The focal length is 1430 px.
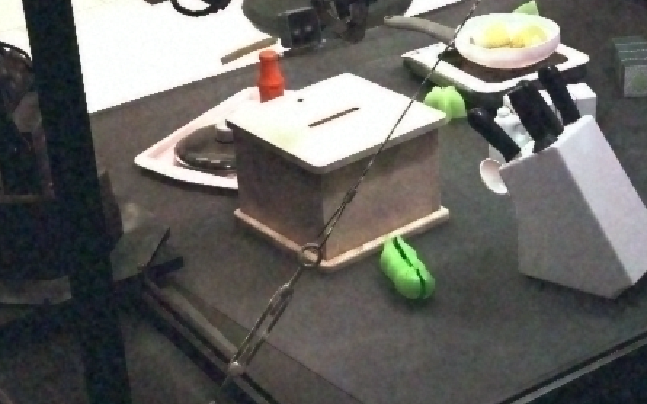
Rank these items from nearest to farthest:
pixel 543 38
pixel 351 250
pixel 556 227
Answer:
1. pixel 556 227
2. pixel 351 250
3. pixel 543 38

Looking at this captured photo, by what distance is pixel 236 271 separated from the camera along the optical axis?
1.29 meters

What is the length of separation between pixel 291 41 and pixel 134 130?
0.834 feet

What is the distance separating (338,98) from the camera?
1348 mm

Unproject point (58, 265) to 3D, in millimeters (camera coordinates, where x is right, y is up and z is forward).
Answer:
(-229, -55, 1235)

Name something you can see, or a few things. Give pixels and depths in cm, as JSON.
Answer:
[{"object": "knife block", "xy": [577, 241], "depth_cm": 119.1}, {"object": "rectangular block", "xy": [633, 80], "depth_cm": 155.7}, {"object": "toy pea pod", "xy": [394, 263], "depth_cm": 124.0}, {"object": "black handled knife", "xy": [553, 80], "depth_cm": 120.8}]

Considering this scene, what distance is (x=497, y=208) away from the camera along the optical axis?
4.471 ft

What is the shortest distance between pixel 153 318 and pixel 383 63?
598 mm

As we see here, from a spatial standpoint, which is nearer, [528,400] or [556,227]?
[528,400]

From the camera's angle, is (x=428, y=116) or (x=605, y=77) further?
(x=605, y=77)

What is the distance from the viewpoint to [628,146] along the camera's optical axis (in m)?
1.46

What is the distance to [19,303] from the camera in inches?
47.49

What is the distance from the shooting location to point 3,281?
124.2 cm

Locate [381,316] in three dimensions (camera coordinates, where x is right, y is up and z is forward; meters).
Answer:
(0.049, -0.096, 1.207)

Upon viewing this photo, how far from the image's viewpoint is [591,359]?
110.3cm

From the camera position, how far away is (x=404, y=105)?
4.340 ft

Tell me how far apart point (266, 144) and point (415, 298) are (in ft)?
0.64

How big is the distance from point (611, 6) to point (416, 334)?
2.604 ft
